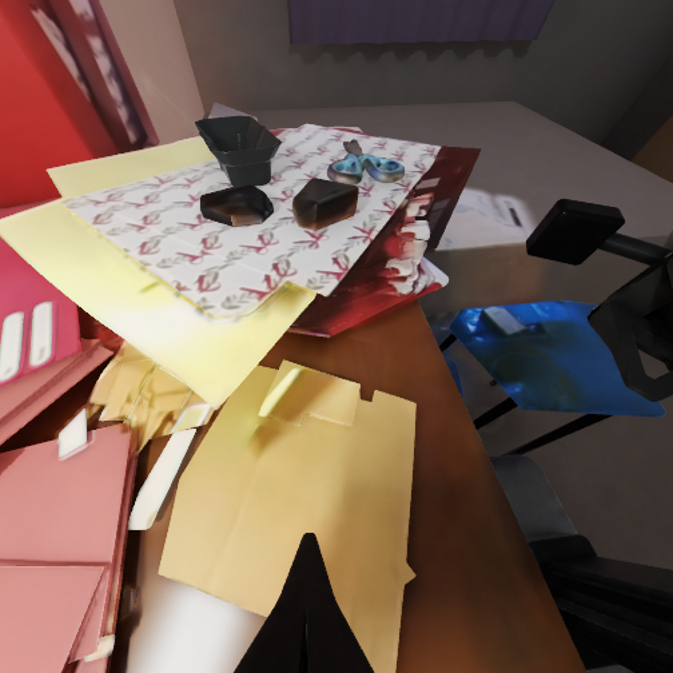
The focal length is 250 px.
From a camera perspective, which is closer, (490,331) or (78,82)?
(78,82)

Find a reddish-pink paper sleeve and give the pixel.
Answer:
(79, 509)

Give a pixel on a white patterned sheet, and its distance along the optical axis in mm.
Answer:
(279, 254), 142 mm

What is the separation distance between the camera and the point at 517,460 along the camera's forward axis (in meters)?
0.696

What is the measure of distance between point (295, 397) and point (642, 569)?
0.626 m

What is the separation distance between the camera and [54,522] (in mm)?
114

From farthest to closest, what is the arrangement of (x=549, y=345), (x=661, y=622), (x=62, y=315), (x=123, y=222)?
(x=549, y=345) → (x=661, y=622) → (x=62, y=315) → (x=123, y=222)

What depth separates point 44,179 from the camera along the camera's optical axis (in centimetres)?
26.1

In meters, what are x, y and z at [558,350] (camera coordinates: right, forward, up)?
(0.437, 0.546, -0.029)

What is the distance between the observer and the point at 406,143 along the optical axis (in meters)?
0.278

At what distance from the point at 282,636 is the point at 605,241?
0.995ft

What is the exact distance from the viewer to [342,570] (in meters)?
0.124

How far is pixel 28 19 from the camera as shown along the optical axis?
19.9 cm

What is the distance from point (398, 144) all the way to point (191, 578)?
1.265ft

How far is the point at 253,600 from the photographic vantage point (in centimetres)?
11.4

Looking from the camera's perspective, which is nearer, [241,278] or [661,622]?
[241,278]

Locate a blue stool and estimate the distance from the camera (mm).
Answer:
[558, 355], 538 mm

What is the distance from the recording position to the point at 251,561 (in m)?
0.122

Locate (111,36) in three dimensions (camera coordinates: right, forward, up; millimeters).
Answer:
(-311, 312, 410)

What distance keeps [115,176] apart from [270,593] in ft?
1.080

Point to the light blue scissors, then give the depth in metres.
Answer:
(371, 166), 0.219 metres
